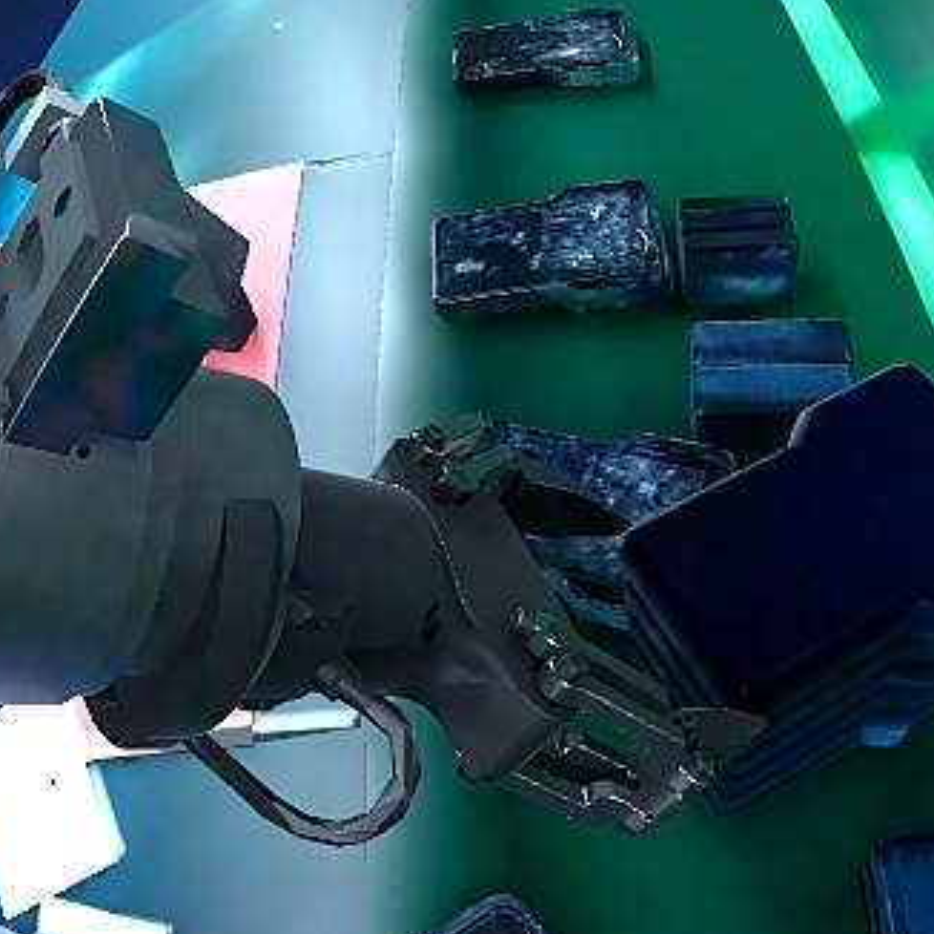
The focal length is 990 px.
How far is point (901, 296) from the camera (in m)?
0.57
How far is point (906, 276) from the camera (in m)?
0.58
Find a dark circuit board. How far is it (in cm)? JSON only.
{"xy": [565, 250], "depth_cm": 58.6}
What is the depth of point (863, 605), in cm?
31.7
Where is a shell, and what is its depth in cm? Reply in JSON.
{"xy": [803, 591], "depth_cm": 32.2}
